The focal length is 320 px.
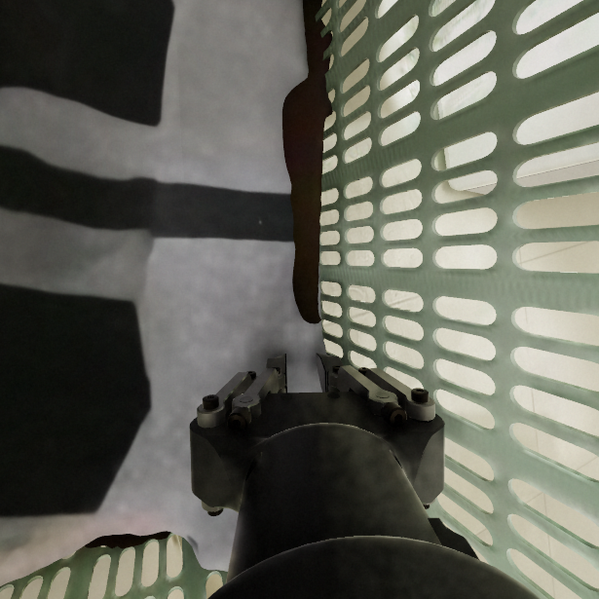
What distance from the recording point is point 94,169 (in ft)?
0.573

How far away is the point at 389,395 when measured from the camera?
0.412ft

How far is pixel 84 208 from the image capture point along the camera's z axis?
0.183 meters

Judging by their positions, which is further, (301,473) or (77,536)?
(77,536)

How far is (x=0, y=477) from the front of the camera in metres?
0.159

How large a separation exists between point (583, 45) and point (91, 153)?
373mm

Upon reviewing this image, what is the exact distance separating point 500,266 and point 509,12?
0.087m

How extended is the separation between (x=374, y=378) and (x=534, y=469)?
0.061 m

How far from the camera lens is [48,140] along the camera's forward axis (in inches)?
6.33

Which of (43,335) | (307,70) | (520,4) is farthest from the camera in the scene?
(307,70)

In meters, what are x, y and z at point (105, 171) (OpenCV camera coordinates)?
(-0.115, -0.076, 0.177)

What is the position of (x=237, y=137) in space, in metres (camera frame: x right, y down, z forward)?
(-0.043, -0.110, 0.203)

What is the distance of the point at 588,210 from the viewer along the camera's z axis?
538 millimetres

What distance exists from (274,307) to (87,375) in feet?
0.392

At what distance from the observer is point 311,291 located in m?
0.217

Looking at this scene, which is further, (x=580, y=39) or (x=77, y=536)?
(x=580, y=39)

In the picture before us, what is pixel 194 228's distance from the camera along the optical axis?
194mm
